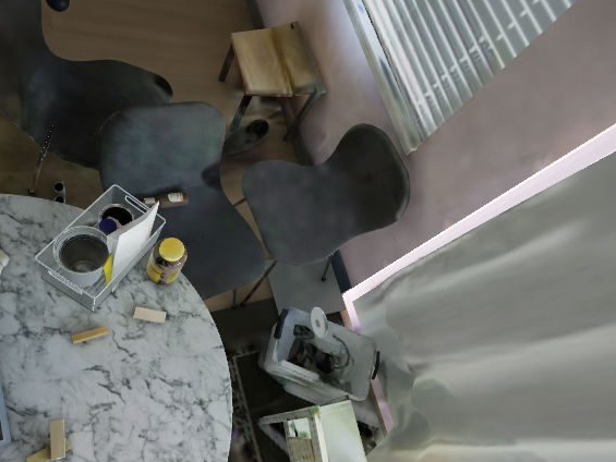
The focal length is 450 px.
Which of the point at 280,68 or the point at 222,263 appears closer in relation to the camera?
the point at 222,263

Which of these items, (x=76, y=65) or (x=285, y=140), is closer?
(x=76, y=65)

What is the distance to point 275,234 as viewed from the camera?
1727 millimetres

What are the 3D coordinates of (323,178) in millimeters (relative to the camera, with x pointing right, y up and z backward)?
(67, 229, -1944)

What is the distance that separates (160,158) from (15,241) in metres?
0.541

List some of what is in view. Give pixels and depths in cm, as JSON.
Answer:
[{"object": "small wooden furniture", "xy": [286, 52], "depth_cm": 234.2}, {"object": "white slab", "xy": [122, 239], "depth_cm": 96.3}, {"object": "clear plastic organizer", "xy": [74, 292], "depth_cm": 102.0}, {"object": "cup", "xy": [79, 246], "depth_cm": 105.3}, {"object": "chair", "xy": [324, 213], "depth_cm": 189.1}]

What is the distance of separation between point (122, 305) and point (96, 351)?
0.121 metres

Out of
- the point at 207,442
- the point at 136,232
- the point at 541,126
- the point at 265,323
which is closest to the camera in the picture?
the point at 136,232

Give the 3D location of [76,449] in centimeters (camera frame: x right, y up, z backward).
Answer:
(-48.8, -46.2, -95.3)

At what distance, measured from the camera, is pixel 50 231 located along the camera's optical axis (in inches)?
44.03

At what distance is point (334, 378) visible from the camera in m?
2.064

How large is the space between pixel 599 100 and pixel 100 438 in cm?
145.6

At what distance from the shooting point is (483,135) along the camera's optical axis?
1.469 m

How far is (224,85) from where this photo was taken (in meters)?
2.548

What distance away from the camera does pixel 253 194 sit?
69.78 inches

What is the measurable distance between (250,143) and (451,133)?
114.9 cm

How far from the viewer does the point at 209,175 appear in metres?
1.671

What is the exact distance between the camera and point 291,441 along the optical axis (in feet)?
5.154
